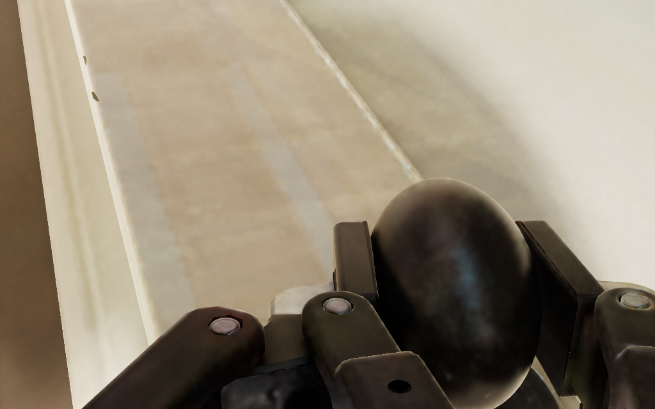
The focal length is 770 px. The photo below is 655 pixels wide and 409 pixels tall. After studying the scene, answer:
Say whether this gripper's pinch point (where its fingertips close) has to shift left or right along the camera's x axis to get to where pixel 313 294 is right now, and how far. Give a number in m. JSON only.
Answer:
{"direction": "left", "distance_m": 0.027}

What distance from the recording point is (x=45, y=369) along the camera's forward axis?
0.43 m

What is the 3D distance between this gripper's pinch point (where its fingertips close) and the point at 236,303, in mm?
75

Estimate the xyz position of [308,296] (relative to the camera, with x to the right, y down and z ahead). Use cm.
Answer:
(-0.3, 1.7, 13.9)

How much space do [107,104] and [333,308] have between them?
0.700 feet

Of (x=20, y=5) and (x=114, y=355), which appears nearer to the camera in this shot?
(x=114, y=355)

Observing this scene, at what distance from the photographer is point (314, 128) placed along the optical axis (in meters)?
0.30

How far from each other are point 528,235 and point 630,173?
0.16m

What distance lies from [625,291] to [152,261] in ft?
0.49

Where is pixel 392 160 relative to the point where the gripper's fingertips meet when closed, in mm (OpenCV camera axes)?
(-1, -28, 108)

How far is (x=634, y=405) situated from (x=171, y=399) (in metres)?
0.06

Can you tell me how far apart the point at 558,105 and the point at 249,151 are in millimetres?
141

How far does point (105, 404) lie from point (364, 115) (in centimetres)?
21.7

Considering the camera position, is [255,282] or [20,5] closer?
[255,282]

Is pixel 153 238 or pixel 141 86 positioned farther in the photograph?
pixel 141 86

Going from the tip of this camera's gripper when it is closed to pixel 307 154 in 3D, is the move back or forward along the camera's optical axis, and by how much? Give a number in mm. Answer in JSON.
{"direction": "forward", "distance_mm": 110}

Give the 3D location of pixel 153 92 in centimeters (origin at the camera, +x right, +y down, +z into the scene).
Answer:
(-7.1, -4.6, 31.6)

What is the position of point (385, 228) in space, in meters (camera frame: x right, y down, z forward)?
(0.012, 0.005, 0.156)

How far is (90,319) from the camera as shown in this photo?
43.8cm

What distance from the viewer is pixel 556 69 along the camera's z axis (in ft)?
1.18

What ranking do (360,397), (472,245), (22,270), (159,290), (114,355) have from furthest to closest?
1. (22,270)
2. (114,355)
3. (159,290)
4. (472,245)
5. (360,397)

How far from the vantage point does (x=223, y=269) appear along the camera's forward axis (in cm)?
23.6

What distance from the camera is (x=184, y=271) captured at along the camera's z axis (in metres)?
0.23

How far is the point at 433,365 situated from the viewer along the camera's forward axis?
13.5 centimetres

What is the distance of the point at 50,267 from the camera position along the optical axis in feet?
1.62

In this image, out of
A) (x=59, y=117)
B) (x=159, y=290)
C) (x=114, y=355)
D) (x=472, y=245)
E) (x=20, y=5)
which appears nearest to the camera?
(x=472, y=245)

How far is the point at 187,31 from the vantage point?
1.174 feet
